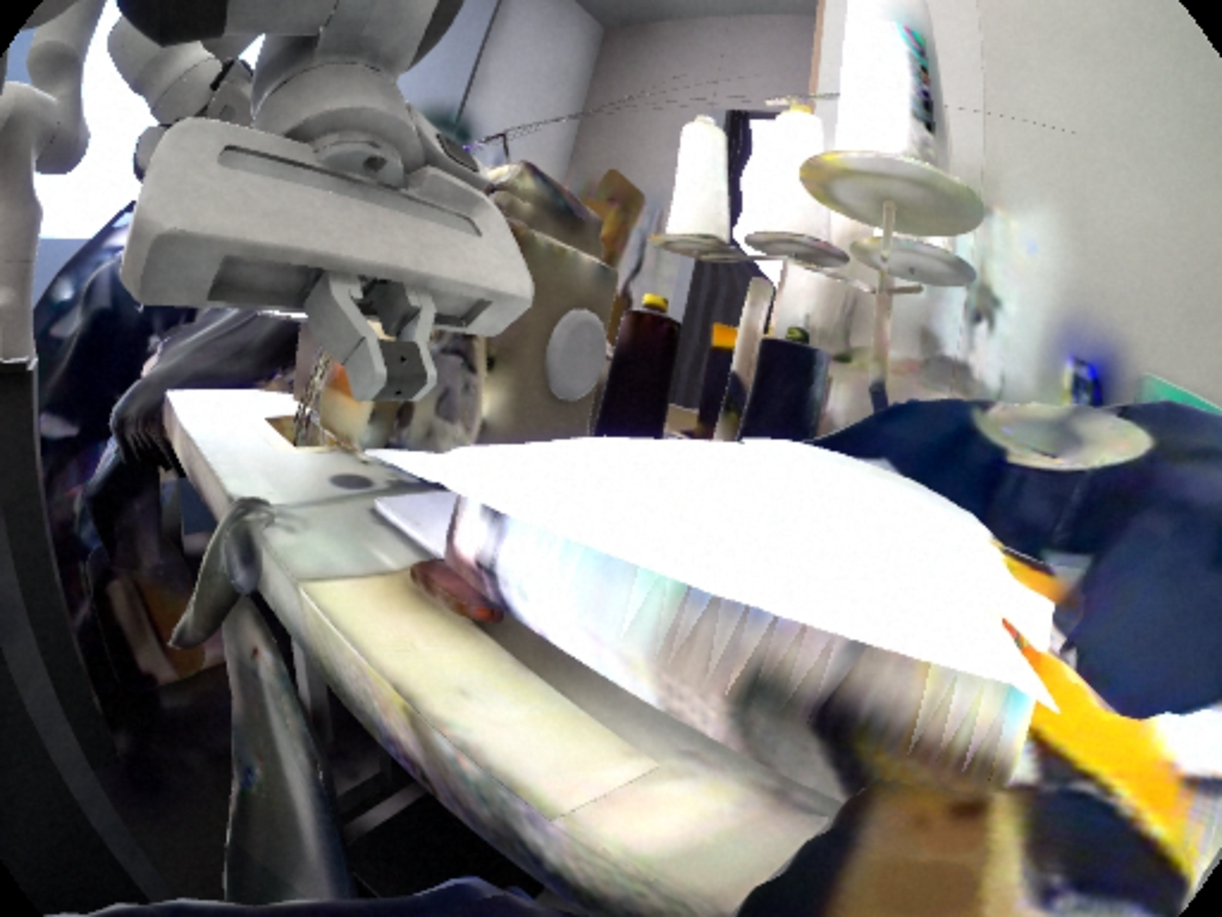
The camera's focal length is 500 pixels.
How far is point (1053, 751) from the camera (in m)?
0.088
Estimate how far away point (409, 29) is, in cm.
17.3
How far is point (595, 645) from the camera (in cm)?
16.4
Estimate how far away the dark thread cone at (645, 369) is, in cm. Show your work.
True size: about 7.1 cm
Endpoints: (611, 362), (672, 375)
Size in pixels = sqrt((672 - 611)^2 + (375 - 362)^2) = 62 px
Depth = focal length * true size / size in pixels = 500 * 7.1 / 62 = 57.3 cm
